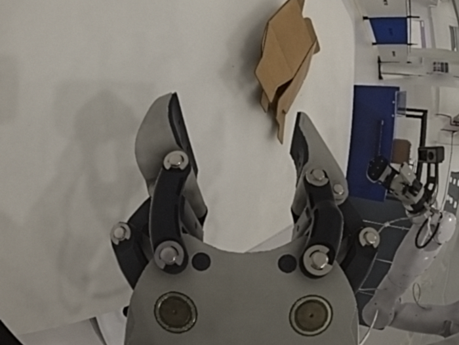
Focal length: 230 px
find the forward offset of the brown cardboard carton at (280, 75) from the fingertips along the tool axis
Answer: 11.3 cm in the pointing direction.
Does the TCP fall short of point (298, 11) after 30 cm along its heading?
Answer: no
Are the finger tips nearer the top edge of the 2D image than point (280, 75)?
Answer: No.
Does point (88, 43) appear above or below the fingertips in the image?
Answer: Point (88, 43) appears above the fingertips in the image.
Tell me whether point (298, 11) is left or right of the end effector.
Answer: From what I can see, right.
